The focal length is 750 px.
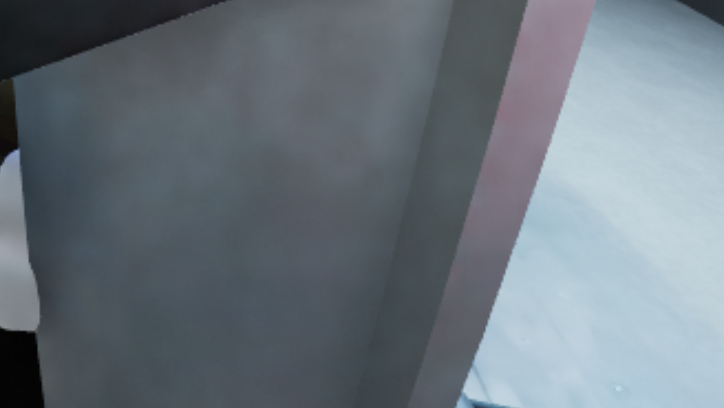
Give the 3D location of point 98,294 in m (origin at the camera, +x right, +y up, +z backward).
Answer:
(-0.020, -0.007, -0.054)

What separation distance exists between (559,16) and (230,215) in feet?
0.072

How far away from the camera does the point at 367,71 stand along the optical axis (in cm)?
4.3

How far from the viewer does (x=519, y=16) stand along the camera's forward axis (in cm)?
3.8

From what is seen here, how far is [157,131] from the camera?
0.045 m

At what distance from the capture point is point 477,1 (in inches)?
1.55

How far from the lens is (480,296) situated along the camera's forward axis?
4.6cm

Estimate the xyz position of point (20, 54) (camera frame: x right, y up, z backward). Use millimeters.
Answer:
(-15, 7, -30)

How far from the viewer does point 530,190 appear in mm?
42

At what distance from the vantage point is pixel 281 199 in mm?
47

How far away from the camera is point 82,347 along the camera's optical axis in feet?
0.193

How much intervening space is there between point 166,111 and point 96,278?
0.054 ft

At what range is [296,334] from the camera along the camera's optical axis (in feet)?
0.174

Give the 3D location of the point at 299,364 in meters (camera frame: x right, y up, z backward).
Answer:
(-0.005, -0.012, -0.055)
